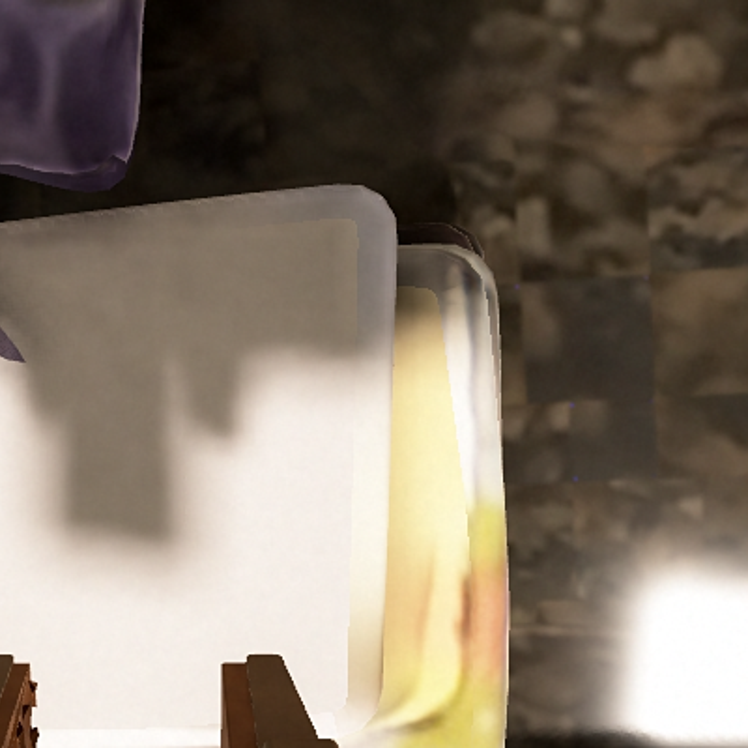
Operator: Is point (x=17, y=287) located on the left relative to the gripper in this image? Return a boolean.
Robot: true
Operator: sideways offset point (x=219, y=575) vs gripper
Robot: right: 13 millimetres
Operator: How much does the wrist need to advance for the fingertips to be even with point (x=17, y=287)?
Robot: 73 millimetres
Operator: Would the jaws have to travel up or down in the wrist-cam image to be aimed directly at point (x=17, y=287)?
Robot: up
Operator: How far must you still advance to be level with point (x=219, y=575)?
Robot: 66 millimetres
